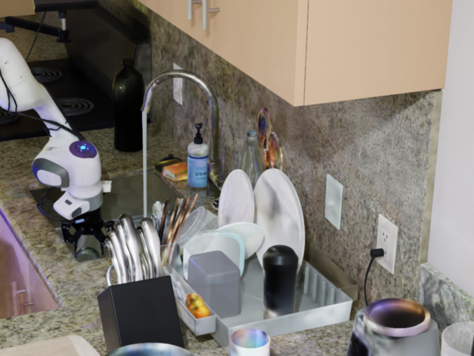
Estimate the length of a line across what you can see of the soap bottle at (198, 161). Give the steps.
Physical size ≈ 12.9 cm
Edge pixels: (198, 144), (198, 188)
Apparent size = 188 - 144 = 44 px
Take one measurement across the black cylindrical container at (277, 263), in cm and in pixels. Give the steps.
Physical size ≈ 6.8 cm
Edge pixels: (263, 282), (296, 282)
Apparent size = 296 - 263 = 33 px
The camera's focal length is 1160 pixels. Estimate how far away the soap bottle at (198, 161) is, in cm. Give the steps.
Depth = focal length · physical size / apparent size = 1160 · 12.9 / 44 = 340.1 cm
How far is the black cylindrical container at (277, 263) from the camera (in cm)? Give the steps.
Depth = focal length · physical size / apparent size = 1160 · 6.8 / 33 = 239.0 cm
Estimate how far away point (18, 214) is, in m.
3.072
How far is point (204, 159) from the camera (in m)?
3.229
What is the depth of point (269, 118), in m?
2.759
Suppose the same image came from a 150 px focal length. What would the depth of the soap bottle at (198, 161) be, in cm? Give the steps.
Depth = focal length · physical size / apparent size = 150 · 12.9 / 44 = 44.0 cm
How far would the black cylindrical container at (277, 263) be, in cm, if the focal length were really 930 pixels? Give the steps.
Depth = focal length · physical size / apparent size = 930 · 6.8 / 33 = 191.6 cm
